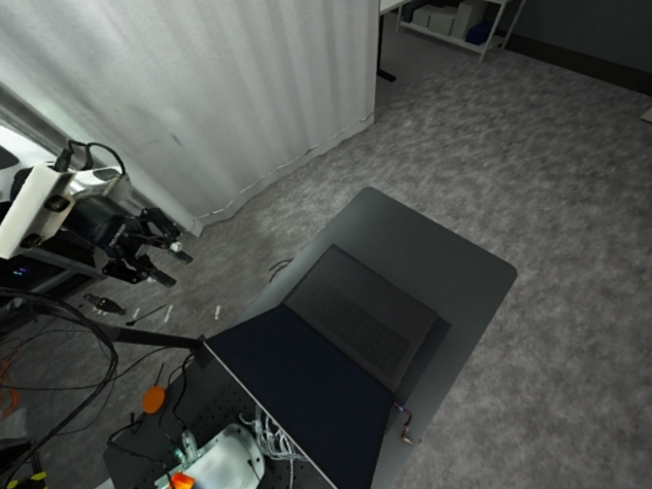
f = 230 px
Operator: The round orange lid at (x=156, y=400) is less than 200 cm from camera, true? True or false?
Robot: true
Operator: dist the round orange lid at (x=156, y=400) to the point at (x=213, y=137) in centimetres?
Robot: 154.3
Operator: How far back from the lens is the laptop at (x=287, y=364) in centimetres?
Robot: 44.1
